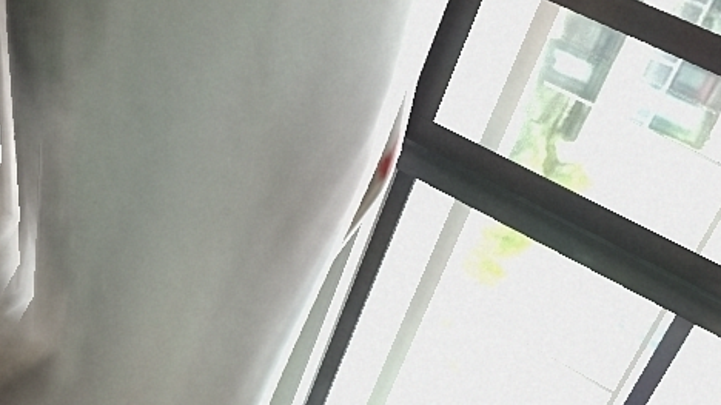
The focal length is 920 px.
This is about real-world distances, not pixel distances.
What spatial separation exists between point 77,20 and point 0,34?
0.01 m

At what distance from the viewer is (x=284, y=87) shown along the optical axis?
0.296ft

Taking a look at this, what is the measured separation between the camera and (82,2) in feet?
0.24

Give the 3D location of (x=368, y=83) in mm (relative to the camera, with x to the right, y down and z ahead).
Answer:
(1, -14, 106)

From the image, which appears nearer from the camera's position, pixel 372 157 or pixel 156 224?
pixel 156 224

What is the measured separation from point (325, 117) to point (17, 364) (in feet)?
0.15

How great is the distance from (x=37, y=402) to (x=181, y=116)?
0.03 m

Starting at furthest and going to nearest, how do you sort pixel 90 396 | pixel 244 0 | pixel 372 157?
pixel 372 157, pixel 244 0, pixel 90 396

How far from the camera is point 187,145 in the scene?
7.8 cm

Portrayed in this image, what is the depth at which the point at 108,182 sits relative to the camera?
0.07 m

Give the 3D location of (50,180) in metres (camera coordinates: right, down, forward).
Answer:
(-0.023, -0.002, 0.068)

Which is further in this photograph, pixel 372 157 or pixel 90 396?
pixel 372 157

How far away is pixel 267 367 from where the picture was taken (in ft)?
0.28

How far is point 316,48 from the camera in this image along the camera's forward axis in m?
0.10

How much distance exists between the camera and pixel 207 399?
75mm

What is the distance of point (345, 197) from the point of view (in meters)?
0.10

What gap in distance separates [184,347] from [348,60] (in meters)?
0.04

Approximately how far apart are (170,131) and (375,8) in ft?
0.13

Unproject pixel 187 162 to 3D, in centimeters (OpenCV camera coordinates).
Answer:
(-1.5, -0.3, 7.8)

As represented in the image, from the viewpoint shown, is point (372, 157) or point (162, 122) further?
point (372, 157)

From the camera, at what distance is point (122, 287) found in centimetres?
7.0

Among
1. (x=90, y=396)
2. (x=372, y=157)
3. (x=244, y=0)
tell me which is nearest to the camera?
(x=90, y=396)
